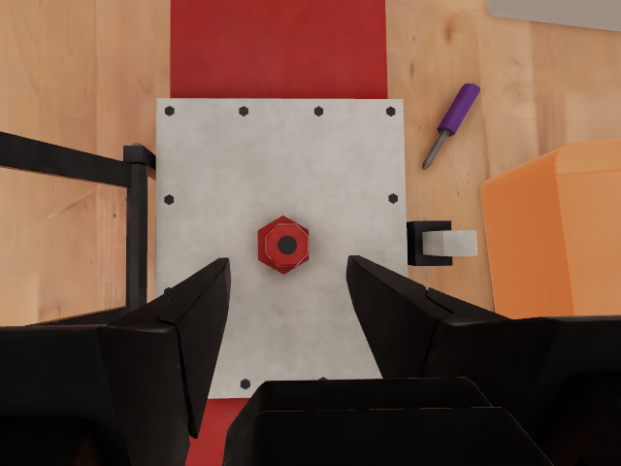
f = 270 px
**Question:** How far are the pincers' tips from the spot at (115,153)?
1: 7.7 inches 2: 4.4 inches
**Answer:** 1

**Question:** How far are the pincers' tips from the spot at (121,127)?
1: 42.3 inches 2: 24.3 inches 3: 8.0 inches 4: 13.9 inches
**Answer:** 3

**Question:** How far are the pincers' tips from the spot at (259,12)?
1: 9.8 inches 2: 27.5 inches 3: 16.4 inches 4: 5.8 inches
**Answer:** 4

